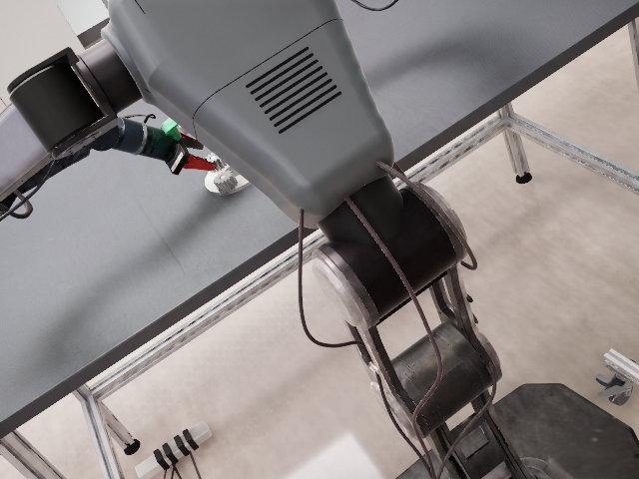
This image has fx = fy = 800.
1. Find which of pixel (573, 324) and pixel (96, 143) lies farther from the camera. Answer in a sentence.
Pixel (573, 324) is more distant.
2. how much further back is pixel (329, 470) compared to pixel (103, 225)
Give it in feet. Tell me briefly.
1.4 ft, approximately.
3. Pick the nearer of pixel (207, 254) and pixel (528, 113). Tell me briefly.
Should be pixel (207, 254).
